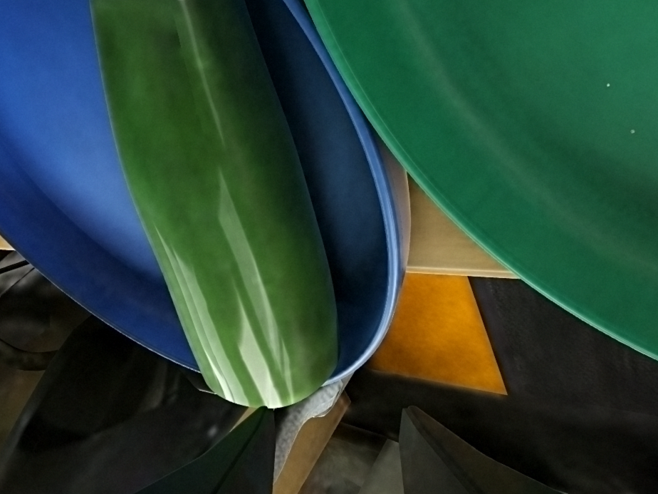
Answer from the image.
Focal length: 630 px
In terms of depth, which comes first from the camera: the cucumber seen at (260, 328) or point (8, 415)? the cucumber seen at (260, 328)
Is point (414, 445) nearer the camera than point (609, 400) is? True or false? true
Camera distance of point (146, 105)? 117 mm
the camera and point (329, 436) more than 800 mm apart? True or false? true
